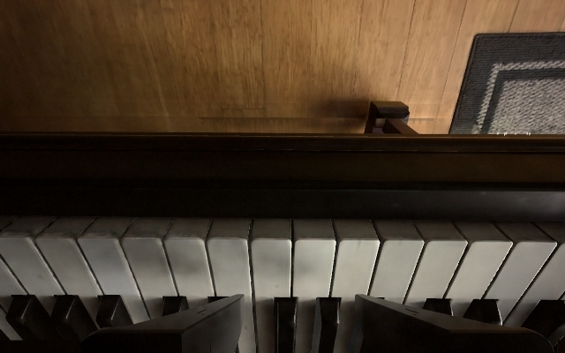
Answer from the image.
(1) Estimate how far the white piano key at pixel column 39, row 273 lies from the point at column 197, row 176 in the physical scene. (Unit: metres)
Solution: 0.111 m
(2) What is the range offset of the point at column 552, row 55 behind the white piano key at pixel column 39, row 273 (metres)?
Solution: 0.617 m
(3) Is it the point at column 220, row 346 or the point at column 197, row 176 that's farther from the camera?
Solution: The point at column 197, row 176
(4) distance from camera to the point at column 15, row 138 (metres)?
Solution: 0.198 m
